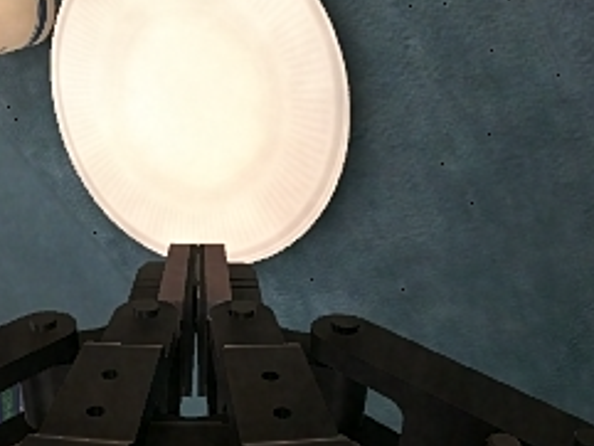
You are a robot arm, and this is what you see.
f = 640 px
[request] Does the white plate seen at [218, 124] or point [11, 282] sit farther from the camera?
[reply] point [11, 282]
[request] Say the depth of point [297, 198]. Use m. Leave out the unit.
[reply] 0.342
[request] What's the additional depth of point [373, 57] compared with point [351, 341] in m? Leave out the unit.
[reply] 0.202
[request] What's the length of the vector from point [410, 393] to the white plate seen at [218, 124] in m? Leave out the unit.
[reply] 0.282
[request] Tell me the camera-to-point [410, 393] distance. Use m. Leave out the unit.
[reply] 0.097
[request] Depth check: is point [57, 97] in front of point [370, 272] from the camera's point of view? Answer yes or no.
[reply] No.
